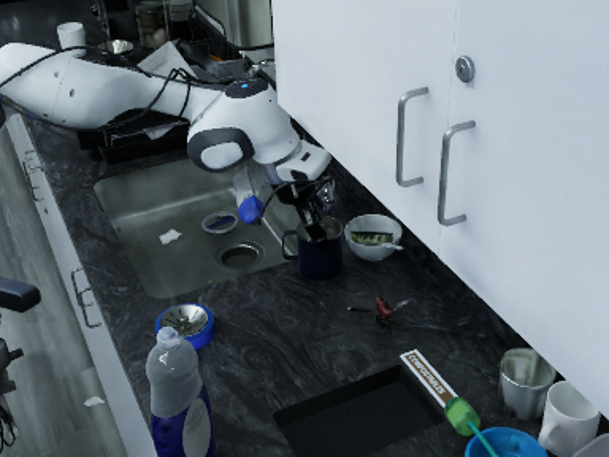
estimated 3D distance, the dish soap bottle @ x=183, y=383 to the green scrub brush @ x=457, y=414:
42 centimeters
estimated 3D distance, the spot at pixel x=283, y=362 to the spot at pixel x=514, y=105:
82 centimeters
estimated 3D distance, the spot at pixel x=187, y=221 to the spot at pixel x=454, y=183:
133 centimeters
estimated 3D distance, the spot at pixel x=165, y=53 to the spot at pixel x=256, y=381:
91 centimeters
sensor-to-green scrub brush @ x=457, y=414 distance:
120 centimeters
the dish soap bottle @ x=183, y=383 depth (from camera):
107 centimeters
depth of the spot at pixel x=256, y=381:
135 centimeters
range to the spot at pixel x=187, y=221:
203 centimeters
